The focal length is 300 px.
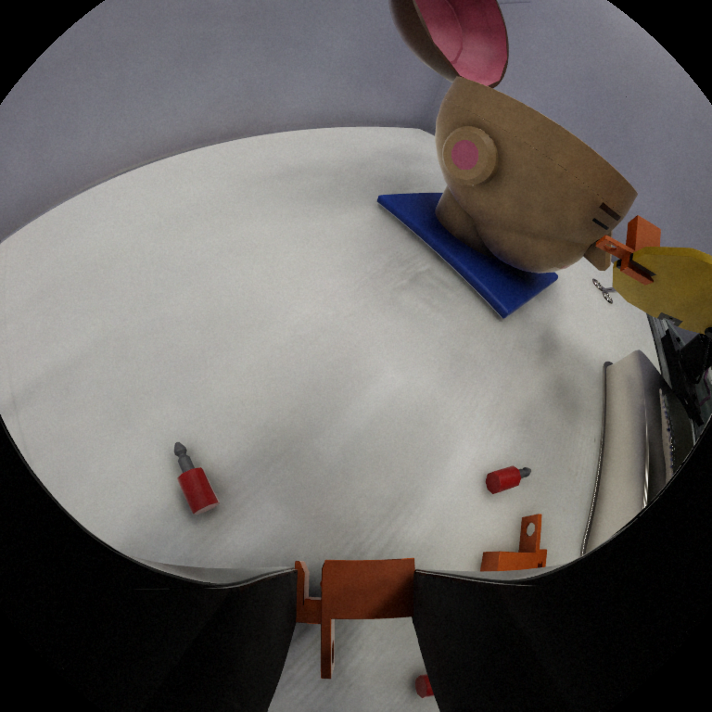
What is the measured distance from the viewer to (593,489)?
15.5 cm

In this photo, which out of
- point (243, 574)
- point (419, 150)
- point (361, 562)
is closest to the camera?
point (243, 574)

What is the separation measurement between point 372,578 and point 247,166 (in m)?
0.361

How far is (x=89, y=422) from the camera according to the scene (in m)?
0.105

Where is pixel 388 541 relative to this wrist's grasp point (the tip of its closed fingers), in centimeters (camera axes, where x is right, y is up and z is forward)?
(1.5, -1.8, 3.9)

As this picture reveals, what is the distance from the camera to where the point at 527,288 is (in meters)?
0.245

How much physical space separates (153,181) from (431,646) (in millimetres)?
383

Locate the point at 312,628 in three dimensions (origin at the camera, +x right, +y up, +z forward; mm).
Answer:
(-18, -112, 87)

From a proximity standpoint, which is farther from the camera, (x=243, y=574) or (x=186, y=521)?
(x=186, y=521)

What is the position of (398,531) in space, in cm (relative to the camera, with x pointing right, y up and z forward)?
(1.9, -8.0, 12.0)

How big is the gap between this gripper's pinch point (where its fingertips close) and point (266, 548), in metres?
0.047

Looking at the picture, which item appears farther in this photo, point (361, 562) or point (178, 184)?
point (178, 184)

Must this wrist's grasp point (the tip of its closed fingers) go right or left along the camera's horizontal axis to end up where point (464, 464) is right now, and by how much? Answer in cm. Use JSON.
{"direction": "right", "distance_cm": 5.9}

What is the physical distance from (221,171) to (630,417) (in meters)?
0.447

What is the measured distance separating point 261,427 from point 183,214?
19.4 centimetres

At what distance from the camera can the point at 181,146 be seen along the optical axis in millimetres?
282

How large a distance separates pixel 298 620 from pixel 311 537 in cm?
4.5

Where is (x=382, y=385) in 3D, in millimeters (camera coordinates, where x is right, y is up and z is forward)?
(14, -16, 162)

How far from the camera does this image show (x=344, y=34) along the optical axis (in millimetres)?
285

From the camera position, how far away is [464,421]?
0.162m

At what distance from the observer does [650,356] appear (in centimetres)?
31.4

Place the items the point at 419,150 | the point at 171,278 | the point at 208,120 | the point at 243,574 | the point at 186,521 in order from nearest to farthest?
the point at 243,574 < the point at 186,521 < the point at 171,278 < the point at 208,120 < the point at 419,150

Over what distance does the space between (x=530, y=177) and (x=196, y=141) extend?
40.1 centimetres

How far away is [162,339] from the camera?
141mm

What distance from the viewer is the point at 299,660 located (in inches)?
3.02

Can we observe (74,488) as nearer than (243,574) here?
No

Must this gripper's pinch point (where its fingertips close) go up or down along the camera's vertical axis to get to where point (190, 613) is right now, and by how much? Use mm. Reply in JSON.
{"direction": "up", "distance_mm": 33}
